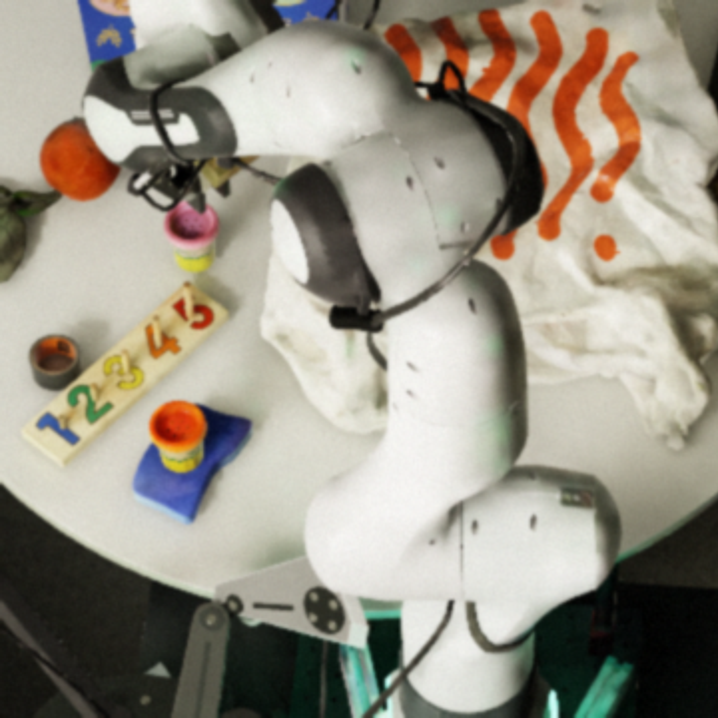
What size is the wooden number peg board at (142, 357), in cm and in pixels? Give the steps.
Physical size ≈ 22.0 cm
Edges: (40, 450), (210, 297)
Size in the image = √((210 - 40)² + (450 - 297)²) = 229 px
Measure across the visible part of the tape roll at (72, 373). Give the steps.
Physical size ≈ 4.7 cm
Edges: (30, 367), (81, 357)
Size in the image = √((81 - 30)² + (367 - 357)²) = 52 px
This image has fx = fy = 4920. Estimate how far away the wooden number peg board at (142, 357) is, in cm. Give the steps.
Depth = focal length × physical size / size in the image = 4920 × 22.0 / 229 = 472.7 cm
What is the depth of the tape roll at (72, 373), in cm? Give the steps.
Depth = focal length × physical size / size in the image = 4920 × 4.7 / 52 = 444.7 cm
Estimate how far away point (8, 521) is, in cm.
566.5
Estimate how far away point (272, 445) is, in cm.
444.6
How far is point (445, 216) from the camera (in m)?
3.796
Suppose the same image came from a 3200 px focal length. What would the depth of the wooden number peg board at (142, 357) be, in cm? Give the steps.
Depth = focal length × physical size / size in the image = 3200 × 22.0 / 229 = 307.4 cm
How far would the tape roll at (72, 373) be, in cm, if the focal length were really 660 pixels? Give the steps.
Depth = focal length × physical size / size in the image = 660 × 4.7 / 52 = 59.7 cm
